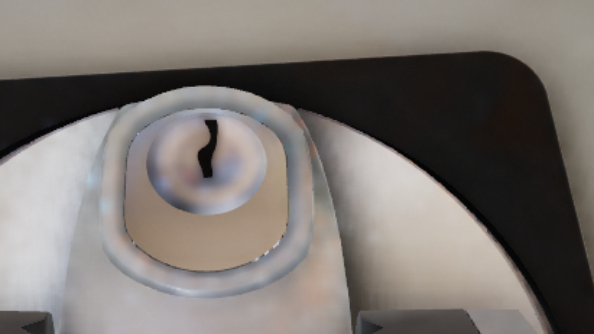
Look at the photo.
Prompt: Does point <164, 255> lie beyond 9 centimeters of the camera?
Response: Yes.

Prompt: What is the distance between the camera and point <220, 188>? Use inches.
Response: Around 4.7 inches.

